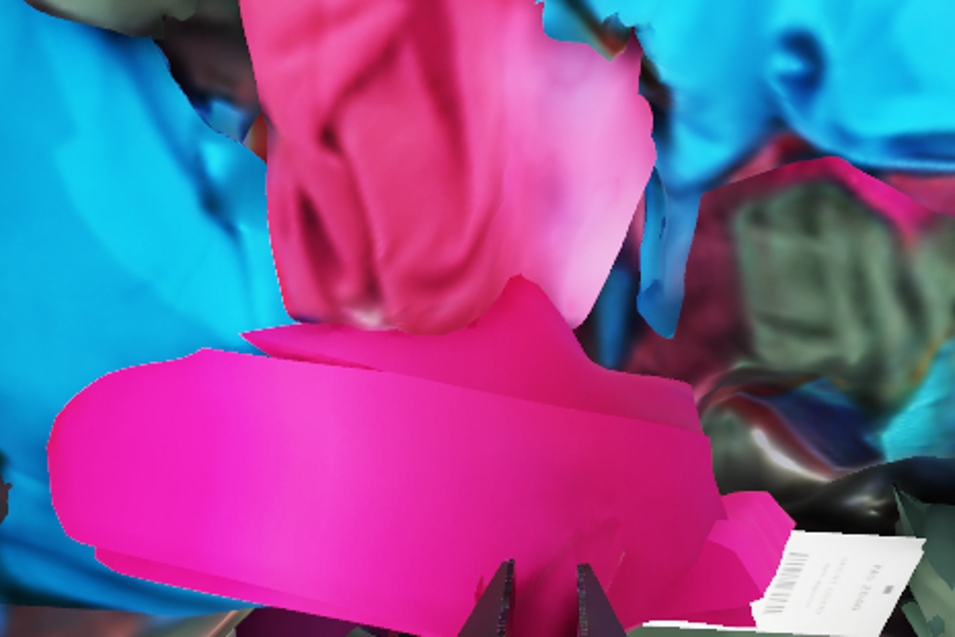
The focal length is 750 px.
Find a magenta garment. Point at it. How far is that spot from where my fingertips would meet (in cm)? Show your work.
Where the fingertips would meet: pixel (546, 564), depth: about 13.7 cm
Magenta garment: pixel (212, 438), depth: about 17.6 cm
Forward = object depth - fingertip depth = 17.6 - 13.7 = 3.9 cm
Right of the fingertips: about -7.9 cm
Down from the fingertips: about -1.6 cm
Distance = sqrt(forward^2 + right^2 + down^2) = sqrt(3.9^2 + (-7.9)^2 + (-1.6)^2) = 9.0 cm
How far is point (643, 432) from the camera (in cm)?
15.3
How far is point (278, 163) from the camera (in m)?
0.160
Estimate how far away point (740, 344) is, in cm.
23.4
